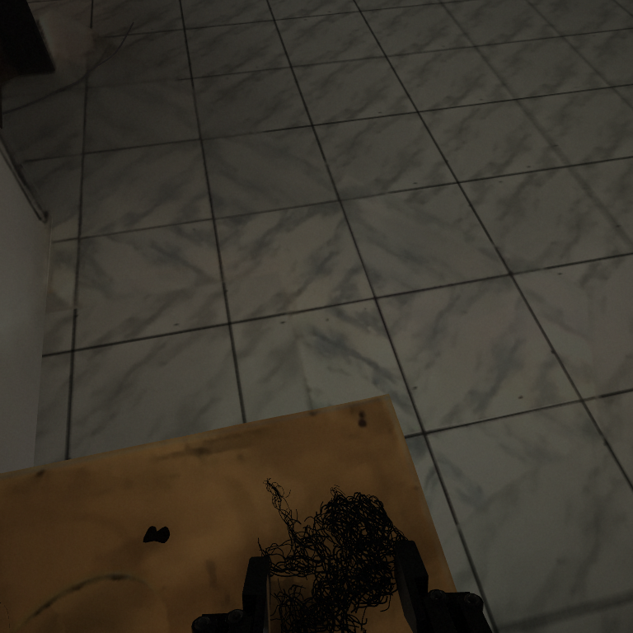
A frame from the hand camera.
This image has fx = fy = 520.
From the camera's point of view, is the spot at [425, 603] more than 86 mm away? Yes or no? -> Yes.
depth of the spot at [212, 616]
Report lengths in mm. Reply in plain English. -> Relative to the camera, the spot at [212, 616] sits at a depth of 166 mm.
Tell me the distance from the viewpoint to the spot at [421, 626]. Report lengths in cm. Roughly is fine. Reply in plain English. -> The spot at [421, 626] appears at a camera distance of 15 cm.
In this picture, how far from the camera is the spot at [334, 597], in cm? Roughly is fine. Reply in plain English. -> Measured from the camera, the spot at [334, 597] is 18 cm away.
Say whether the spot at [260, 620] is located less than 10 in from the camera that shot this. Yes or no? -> Yes.
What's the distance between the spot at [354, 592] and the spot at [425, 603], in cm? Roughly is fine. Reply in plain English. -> As the crow flies, the spot at [354, 592] to the spot at [425, 603] is 3 cm.
